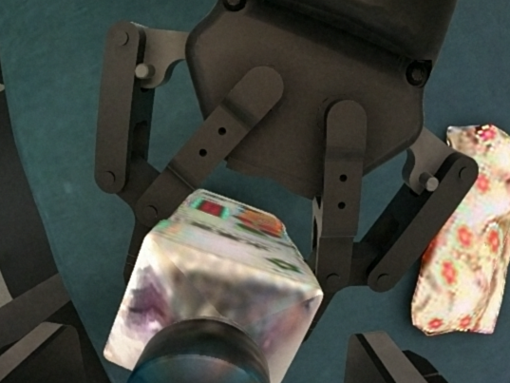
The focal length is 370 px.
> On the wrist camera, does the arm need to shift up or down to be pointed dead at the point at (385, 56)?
Should be up.
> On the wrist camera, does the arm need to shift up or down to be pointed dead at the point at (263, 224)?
Should be up.
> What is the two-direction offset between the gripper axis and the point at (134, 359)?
You'd move 25mm left and 12mm down.
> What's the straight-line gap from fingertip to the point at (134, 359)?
Looks like 37mm.
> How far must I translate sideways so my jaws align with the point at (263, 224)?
Estimate: 17mm right.
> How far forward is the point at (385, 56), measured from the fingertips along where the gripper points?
The point at (385, 56): 37mm.
